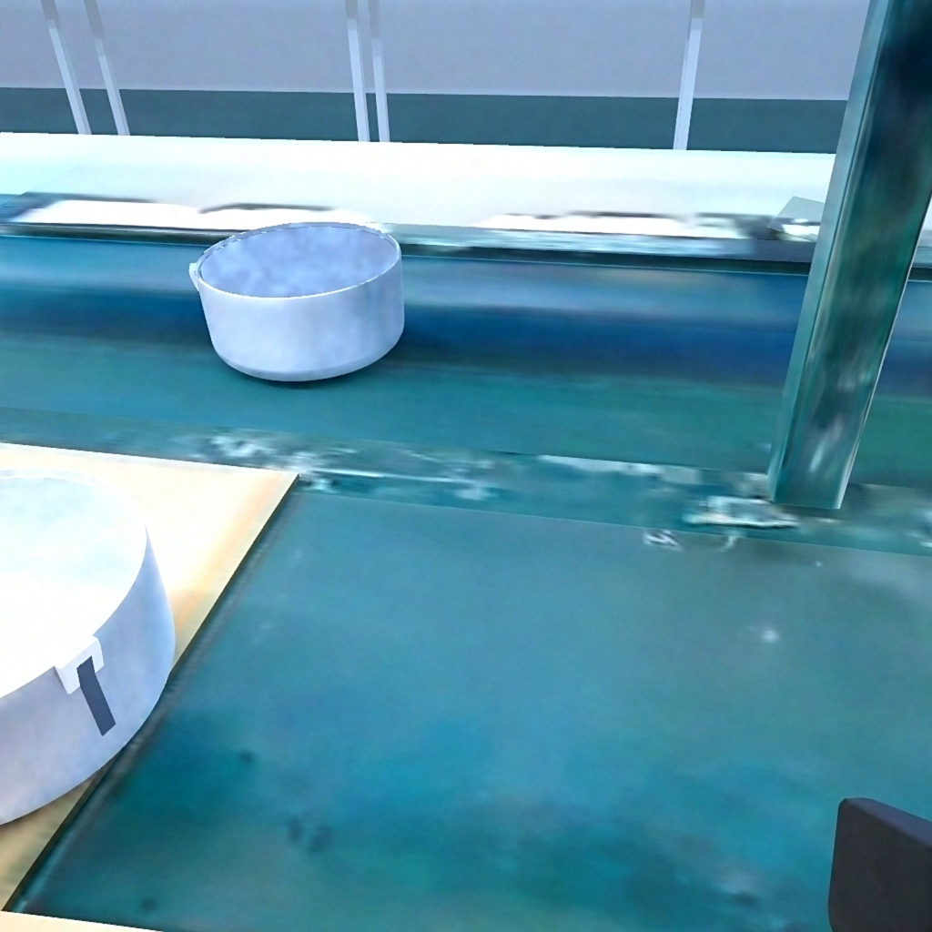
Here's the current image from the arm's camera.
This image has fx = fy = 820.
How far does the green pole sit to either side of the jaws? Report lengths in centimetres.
22.0 right
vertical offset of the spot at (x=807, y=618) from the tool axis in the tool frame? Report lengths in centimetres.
12.0 down
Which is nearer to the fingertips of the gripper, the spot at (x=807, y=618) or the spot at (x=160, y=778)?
spot at (x=160, y=778)
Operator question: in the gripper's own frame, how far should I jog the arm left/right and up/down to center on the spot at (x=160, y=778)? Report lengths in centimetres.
13.3 left, 16.4 down
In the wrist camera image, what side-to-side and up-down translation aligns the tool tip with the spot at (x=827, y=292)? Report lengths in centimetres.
20.2 right, 5.3 up
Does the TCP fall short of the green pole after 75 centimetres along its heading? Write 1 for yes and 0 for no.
0
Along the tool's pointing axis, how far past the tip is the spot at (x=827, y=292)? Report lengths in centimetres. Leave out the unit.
37.8
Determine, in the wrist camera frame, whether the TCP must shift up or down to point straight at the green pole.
up
